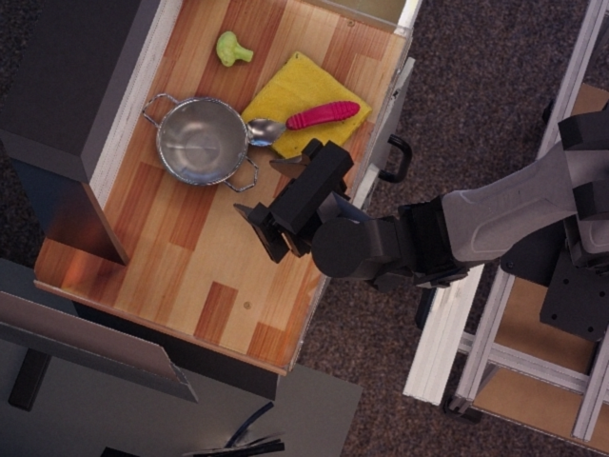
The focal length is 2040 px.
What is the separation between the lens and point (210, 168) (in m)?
2.178

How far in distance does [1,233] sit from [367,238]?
0.920 m

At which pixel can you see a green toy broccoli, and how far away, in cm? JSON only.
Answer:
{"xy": [227, 43], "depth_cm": 218.3}

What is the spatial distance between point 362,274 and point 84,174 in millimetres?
296

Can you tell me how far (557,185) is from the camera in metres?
1.787

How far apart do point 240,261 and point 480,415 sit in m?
0.581

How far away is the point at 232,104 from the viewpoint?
2.195 metres

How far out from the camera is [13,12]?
275.6cm

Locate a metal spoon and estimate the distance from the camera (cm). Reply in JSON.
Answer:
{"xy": [272, 130], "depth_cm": 218.0}

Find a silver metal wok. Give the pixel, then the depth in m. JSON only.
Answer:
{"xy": [199, 158], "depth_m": 2.180}

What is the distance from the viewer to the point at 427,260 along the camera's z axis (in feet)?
6.373

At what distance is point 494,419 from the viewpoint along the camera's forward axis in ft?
8.720

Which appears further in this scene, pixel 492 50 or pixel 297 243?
pixel 492 50

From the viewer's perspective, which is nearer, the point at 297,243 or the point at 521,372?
the point at 297,243

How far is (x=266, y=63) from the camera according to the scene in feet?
7.236

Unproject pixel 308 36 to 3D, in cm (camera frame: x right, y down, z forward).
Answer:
(0.5, -20.8, 221.3)

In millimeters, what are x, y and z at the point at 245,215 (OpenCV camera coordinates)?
(-61, -13, 2084)

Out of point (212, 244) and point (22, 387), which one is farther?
point (22, 387)

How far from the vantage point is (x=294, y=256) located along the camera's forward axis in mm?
2161

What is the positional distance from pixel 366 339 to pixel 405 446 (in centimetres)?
14.8
